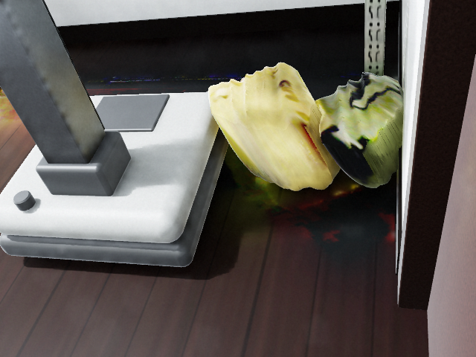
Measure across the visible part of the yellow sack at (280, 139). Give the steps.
Real size: about 31.5 cm
Opposite edges: (245, 76), (308, 187)
Size in the image = sqrt((308 - 245)^2 + (187 - 76)^2) = 128 px
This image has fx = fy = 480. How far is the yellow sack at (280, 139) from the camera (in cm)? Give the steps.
Distance = focal length * real size / size in the image = 480 * 31.5 / 128 = 118.1 cm
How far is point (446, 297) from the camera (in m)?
0.624
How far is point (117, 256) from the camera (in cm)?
106.8
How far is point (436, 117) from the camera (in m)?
0.613
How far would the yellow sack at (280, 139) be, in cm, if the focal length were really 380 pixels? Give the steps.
Distance = focal length * real size / size in the image = 380 * 31.5 / 128 = 93.5 cm
